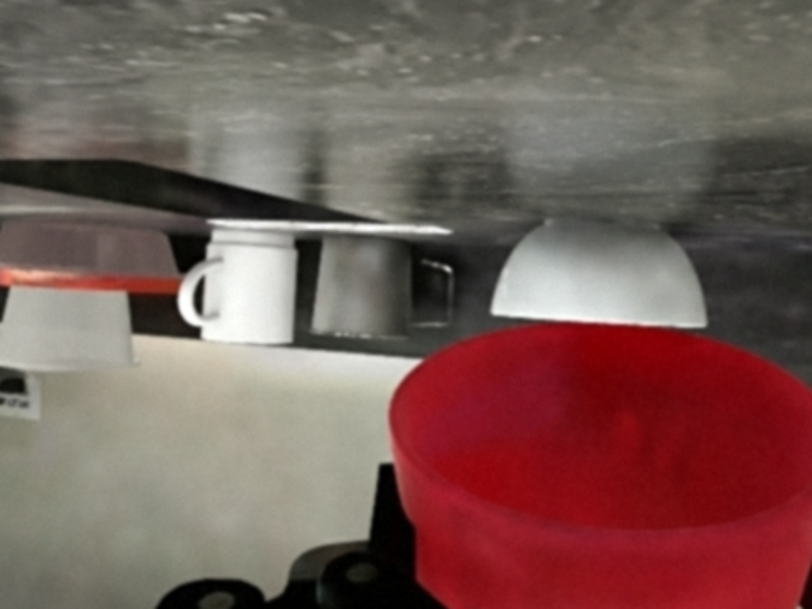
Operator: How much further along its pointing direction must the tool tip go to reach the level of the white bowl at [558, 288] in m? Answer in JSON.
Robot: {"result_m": 0.232}
